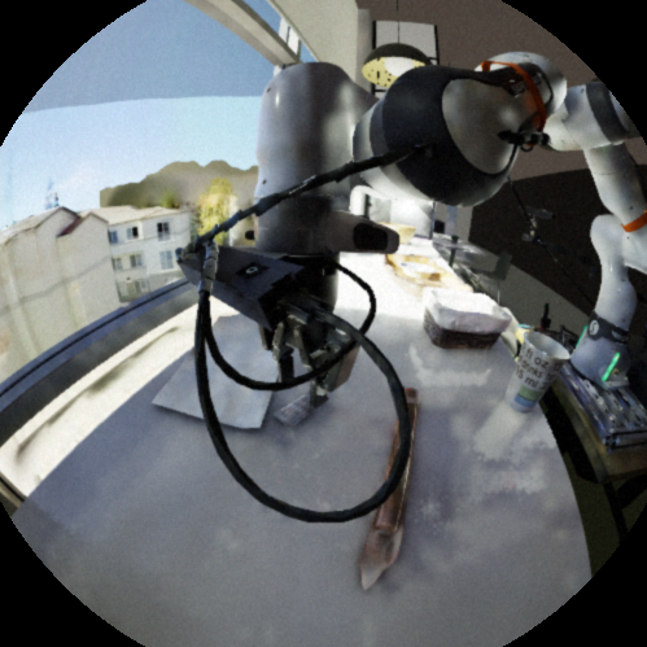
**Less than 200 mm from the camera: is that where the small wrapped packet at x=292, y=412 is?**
no

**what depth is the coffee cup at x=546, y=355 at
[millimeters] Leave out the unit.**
255

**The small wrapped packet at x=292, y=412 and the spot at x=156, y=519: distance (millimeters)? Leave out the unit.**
212

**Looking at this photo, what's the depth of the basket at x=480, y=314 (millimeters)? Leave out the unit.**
434

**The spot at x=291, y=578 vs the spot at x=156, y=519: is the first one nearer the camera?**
yes

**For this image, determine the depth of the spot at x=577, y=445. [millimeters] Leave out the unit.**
291

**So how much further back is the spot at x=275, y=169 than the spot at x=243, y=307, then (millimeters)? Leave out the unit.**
24

